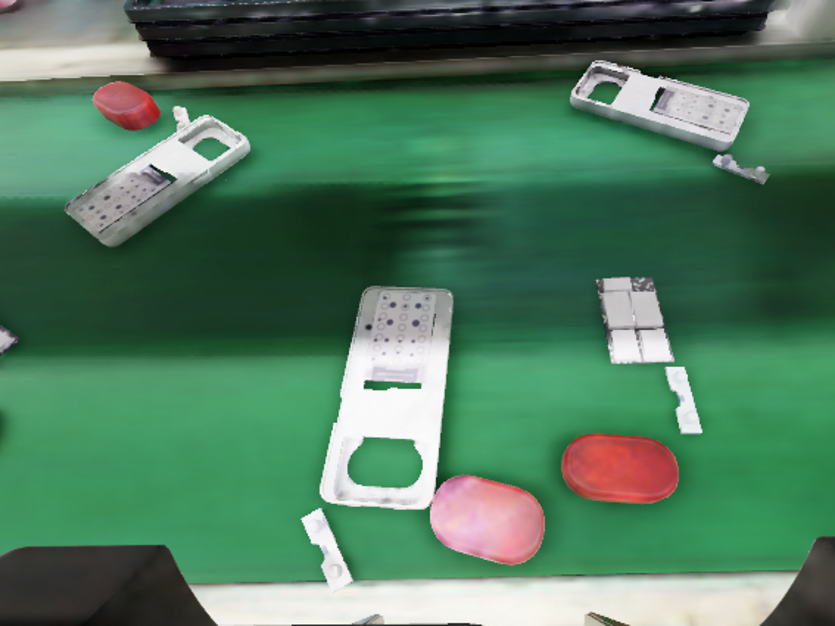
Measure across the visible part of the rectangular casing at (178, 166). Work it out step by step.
Physical size ≈ 14.0 cm
Edge pixels: (85, 228), (233, 130)
Apparent size = √((233 - 85)² + (228 - 130)²) = 178 px
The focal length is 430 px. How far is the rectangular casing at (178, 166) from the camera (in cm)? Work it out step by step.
Depth = focal length × physical size / apparent size = 430 × 14.0 / 178 = 33.8 cm
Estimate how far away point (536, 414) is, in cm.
25.4
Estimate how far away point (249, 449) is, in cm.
25.0
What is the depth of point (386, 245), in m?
0.32
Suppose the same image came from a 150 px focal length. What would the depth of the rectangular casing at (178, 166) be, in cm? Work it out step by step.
Depth = focal length × physical size / apparent size = 150 × 14.0 / 178 = 11.8 cm
